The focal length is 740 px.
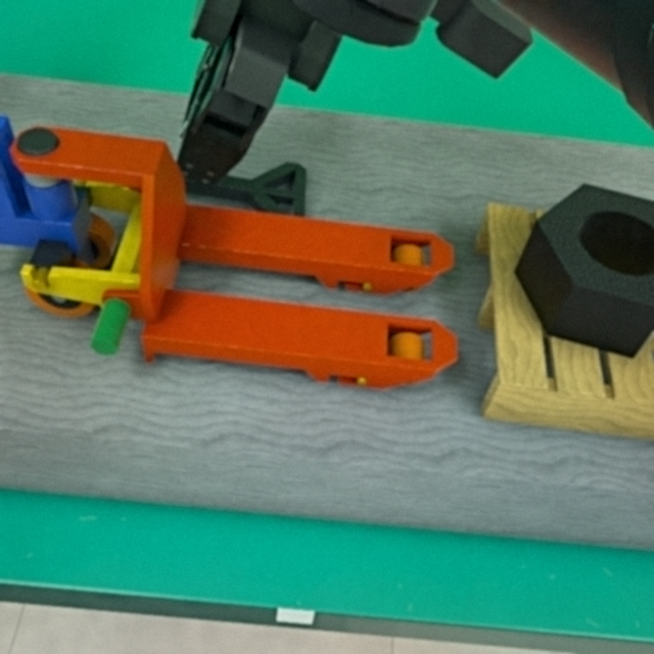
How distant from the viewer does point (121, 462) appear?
419mm

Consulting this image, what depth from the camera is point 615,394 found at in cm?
40.0

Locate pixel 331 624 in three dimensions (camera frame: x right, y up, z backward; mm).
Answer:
(3, -180, -448)

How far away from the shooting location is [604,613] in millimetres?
446

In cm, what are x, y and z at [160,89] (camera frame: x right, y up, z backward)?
(-16.1, 23.1, -72.1)

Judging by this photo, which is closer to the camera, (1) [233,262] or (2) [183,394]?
(2) [183,394]

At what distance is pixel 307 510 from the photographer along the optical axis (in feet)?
1.491

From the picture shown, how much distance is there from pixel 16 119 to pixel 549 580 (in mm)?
491

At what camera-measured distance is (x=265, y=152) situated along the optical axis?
55.4 centimetres

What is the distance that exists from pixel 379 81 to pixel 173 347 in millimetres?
459

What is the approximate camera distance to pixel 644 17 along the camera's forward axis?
13.3 cm

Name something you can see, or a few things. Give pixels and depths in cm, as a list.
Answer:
- shaft (101,339): 38.1 cm
- black hexagonal nut (575,284): 38.6 cm
- pallet (507,306): 43.2 cm

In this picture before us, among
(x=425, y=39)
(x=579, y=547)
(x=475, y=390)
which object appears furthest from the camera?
(x=425, y=39)

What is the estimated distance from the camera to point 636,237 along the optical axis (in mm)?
431

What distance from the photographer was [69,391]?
1.359ft

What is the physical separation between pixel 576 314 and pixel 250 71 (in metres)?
0.215

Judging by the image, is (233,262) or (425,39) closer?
(233,262)

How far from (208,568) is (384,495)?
0.374ft
